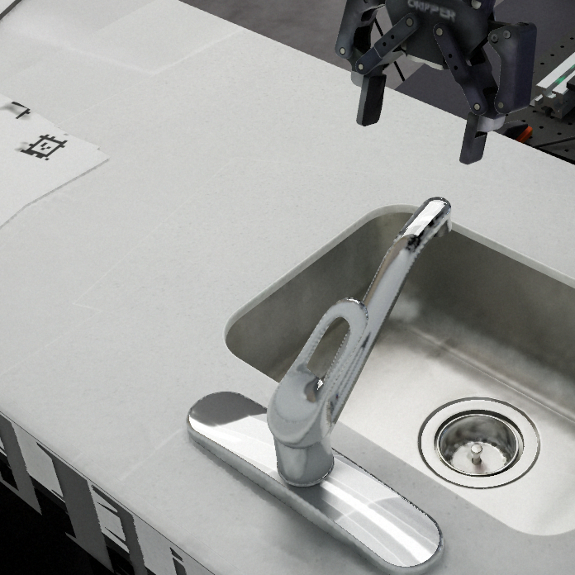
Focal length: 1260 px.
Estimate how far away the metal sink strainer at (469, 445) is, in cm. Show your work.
True size ~ 7.8 cm
Edges: (437, 445), (518, 445)
Apparent size = 518 - 437 = 81 px
Distance from the camera = focal length * true size / apparent size = 1260 * 7.8 / 81 = 121.3 cm
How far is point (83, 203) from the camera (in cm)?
130.0
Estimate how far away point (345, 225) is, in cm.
124.6
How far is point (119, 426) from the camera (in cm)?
105.5
